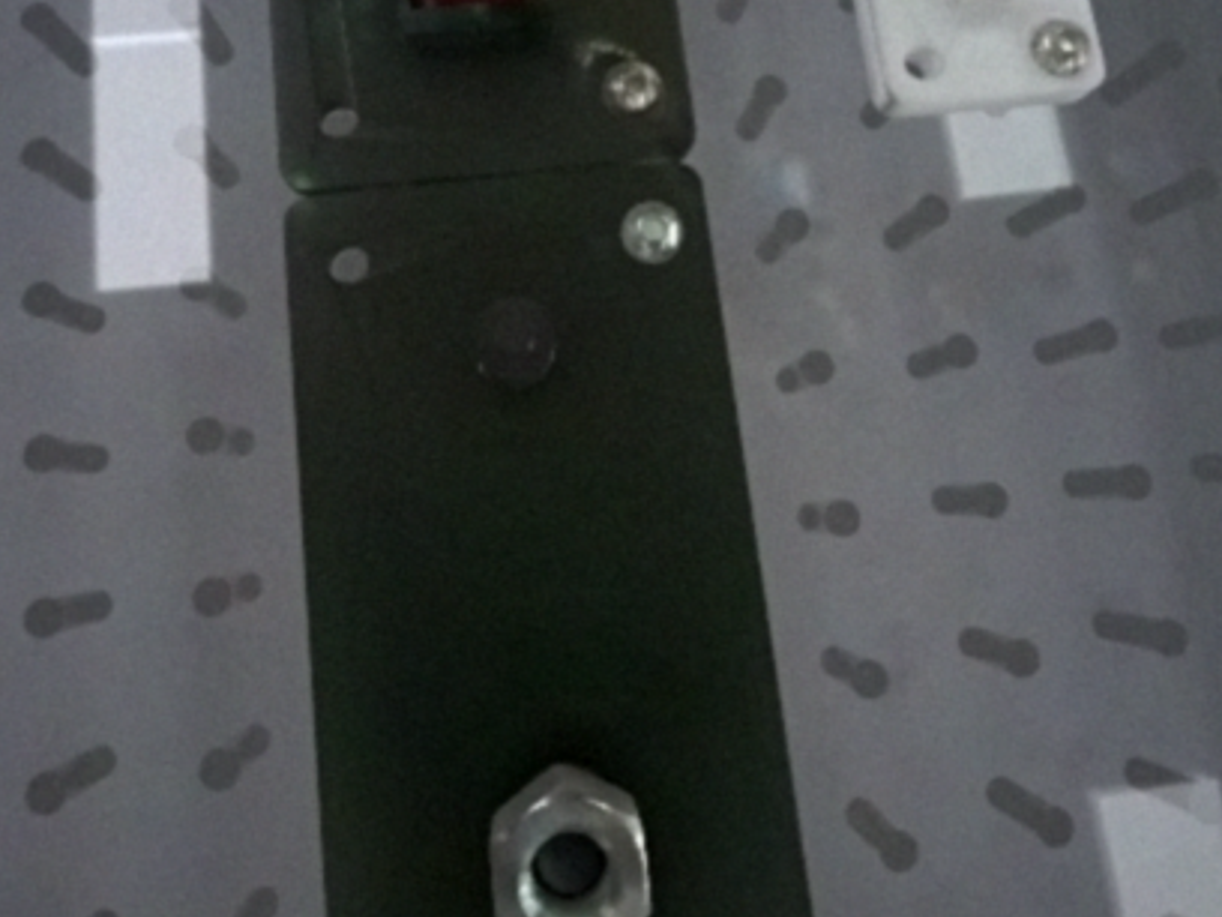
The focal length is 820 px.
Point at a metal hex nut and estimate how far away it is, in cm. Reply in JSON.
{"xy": [615, 897], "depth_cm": 10.0}
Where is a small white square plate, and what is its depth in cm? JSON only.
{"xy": [1004, 25], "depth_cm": 14.3}
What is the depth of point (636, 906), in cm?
9.9
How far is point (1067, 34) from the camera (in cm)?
14.2
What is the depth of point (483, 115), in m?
0.14
